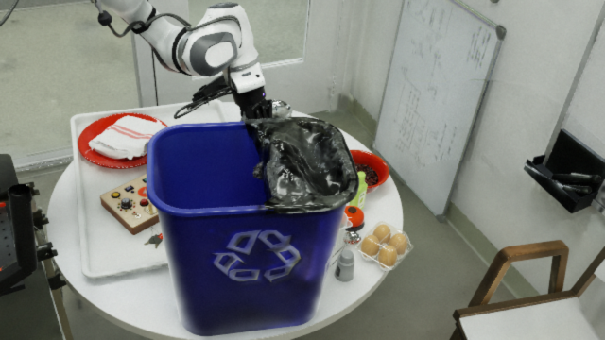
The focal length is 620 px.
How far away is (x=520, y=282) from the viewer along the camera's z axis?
2353 millimetres

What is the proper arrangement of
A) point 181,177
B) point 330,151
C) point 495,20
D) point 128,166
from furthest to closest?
1. point 495,20
2. point 128,166
3. point 181,177
4. point 330,151

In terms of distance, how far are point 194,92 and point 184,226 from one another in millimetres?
1899

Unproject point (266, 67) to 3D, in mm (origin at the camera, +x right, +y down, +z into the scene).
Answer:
(-174, -491, 2953)

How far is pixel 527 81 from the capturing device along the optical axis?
82.55 inches

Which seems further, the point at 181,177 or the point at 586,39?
the point at 586,39

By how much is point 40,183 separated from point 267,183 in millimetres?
1949

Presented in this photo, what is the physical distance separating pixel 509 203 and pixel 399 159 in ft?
2.238

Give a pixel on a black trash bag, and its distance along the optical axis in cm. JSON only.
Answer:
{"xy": [305, 165], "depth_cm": 113.2}

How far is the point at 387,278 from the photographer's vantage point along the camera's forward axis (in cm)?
241.4

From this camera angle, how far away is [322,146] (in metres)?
1.207

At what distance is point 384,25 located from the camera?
111.58 inches

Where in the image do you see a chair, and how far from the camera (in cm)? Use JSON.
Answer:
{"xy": [565, 310], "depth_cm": 184.2}

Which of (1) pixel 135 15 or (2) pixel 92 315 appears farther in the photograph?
(2) pixel 92 315

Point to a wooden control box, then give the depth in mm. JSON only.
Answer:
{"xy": [126, 199], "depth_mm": 1505}

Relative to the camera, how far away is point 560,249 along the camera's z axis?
1.744 m

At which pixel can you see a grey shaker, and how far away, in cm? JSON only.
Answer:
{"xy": [345, 271], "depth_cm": 139.7}

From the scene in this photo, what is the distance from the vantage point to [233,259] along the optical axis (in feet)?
3.670

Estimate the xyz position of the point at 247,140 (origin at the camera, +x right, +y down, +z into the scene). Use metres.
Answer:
(-0.112, -0.060, 1.245)

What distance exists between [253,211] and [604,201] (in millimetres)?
1335

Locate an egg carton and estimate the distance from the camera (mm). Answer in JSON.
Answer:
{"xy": [378, 243], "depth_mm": 1422}

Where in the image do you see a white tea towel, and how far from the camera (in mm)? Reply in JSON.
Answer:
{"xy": [128, 142], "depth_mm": 1686}

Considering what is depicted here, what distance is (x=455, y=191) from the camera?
102.92 inches
